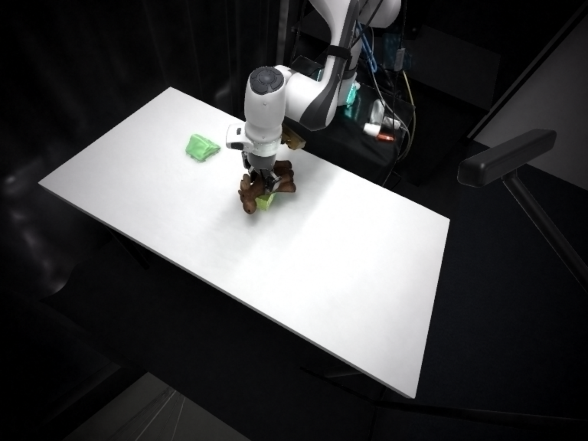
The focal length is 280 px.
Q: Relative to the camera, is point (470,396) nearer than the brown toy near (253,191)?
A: no
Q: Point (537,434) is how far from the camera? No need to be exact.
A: 135 cm
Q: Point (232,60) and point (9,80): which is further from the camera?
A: point (232,60)
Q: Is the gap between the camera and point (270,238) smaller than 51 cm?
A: no
